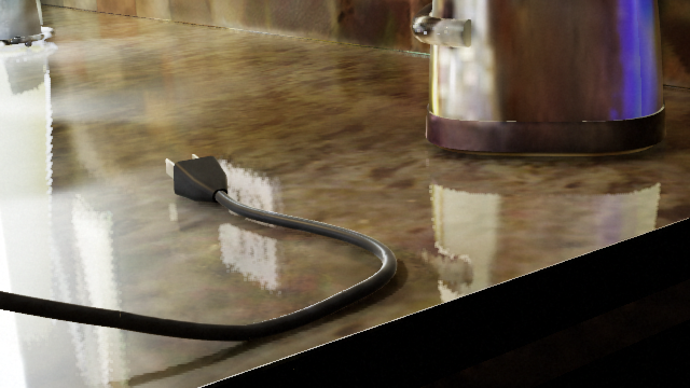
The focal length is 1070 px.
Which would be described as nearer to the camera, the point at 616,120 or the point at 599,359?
the point at 599,359

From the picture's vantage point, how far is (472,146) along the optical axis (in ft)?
1.641

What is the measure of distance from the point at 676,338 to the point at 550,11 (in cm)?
16.0

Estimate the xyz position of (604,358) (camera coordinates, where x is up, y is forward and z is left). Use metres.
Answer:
(-0.058, 0.377, -0.092)

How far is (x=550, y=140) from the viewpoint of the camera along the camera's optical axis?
0.490 metres

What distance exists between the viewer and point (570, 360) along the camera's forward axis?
1.228 feet

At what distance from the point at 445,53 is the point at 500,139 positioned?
4.8 centimetres

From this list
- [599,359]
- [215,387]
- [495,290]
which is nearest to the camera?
[215,387]

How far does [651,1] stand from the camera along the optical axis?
1.605 feet

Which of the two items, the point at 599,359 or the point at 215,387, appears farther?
the point at 599,359

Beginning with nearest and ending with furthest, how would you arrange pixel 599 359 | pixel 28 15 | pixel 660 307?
pixel 599 359 → pixel 660 307 → pixel 28 15

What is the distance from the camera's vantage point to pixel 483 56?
49.0 cm

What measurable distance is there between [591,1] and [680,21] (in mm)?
186

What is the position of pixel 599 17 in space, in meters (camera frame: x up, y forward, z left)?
(0.079, 0.477, -0.114)

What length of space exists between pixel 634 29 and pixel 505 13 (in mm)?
59

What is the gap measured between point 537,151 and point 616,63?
5.3 centimetres

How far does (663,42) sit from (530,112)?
20.1 centimetres

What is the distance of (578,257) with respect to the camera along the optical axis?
35.3 centimetres

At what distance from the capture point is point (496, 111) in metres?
0.494

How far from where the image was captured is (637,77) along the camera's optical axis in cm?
48.6

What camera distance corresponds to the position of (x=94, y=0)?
1.278m

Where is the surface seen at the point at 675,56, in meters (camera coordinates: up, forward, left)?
(0.083, 0.645, -0.200)

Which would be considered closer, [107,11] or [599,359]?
[599,359]
